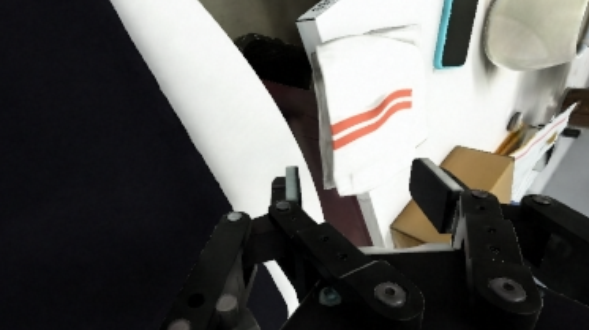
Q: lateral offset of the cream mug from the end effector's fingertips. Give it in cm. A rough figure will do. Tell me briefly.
Roughly 27 cm to the right for the cream mug.
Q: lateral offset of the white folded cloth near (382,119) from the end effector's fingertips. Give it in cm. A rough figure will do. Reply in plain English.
Roughly 6 cm to the right for the white folded cloth.
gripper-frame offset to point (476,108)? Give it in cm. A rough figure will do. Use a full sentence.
Go 27 cm to the right, 5 cm down and 34 cm forward.
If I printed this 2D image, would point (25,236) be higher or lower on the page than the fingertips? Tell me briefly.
In the 2D image, point (25,236) appears lower than the fingertips.
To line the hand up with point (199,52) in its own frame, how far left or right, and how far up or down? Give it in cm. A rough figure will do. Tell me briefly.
Shift 9 cm to the left and 6 cm up.
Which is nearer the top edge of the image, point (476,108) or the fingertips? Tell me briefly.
Point (476,108) is closer to the top edge than the fingertips.
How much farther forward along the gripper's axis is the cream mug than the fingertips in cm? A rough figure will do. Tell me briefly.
27 cm or so.
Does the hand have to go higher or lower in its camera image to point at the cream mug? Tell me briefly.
Camera frame says up.
